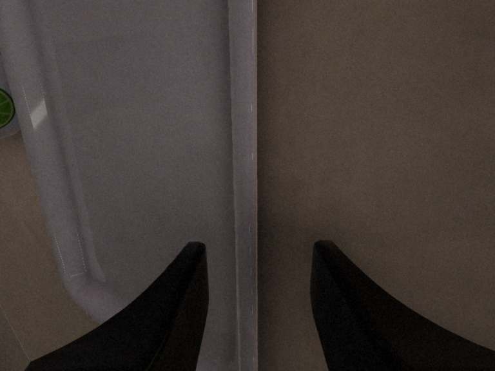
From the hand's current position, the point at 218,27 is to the left.
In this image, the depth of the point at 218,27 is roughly 0.14 m.
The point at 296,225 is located 0.03 m from the end effector's fingertips.
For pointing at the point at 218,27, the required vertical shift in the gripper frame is up.
